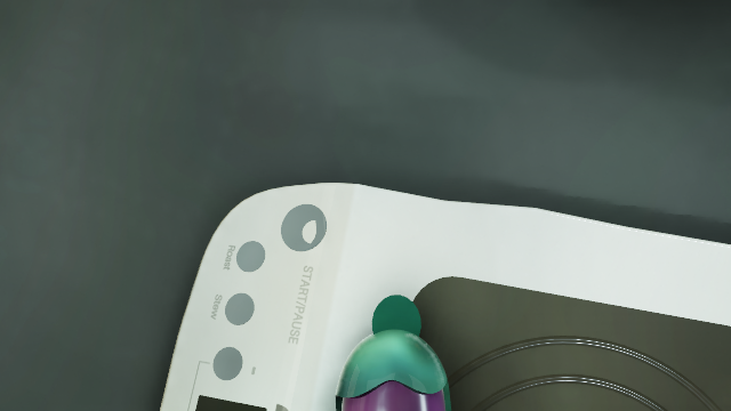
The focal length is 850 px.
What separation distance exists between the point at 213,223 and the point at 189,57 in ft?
0.190

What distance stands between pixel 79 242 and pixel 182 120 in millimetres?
50

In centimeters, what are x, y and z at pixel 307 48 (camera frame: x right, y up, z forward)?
(-1.9, 5.2, 27.9)

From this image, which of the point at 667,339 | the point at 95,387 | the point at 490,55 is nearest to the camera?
the point at 667,339

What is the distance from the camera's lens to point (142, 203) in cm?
26.7

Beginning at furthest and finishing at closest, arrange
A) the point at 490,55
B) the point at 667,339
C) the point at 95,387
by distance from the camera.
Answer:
the point at 490,55 > the point at 95,387 > the point at 667,339

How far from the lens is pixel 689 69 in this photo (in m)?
0.271

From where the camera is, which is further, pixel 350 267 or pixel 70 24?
pixel 70 24

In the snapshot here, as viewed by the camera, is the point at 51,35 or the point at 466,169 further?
the point at 51,35

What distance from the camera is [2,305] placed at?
0.260 metres

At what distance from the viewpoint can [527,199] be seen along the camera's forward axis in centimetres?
26.2

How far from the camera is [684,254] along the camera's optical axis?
221 millimetres

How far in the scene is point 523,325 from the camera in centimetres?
21.8

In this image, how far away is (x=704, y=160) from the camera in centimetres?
26.2

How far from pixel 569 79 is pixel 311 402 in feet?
0.436

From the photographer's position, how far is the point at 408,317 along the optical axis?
0.679ft

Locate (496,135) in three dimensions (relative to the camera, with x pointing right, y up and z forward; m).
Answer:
(0.041, 0.022, 0.268)

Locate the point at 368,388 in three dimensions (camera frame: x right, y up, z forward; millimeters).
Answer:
(1, -41, 190)

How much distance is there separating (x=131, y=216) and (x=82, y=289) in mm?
27

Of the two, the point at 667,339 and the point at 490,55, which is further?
the point at 490,55

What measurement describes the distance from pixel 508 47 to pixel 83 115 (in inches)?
5.52

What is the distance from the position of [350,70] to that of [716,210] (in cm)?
12.2

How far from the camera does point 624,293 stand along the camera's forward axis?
8.63 inches
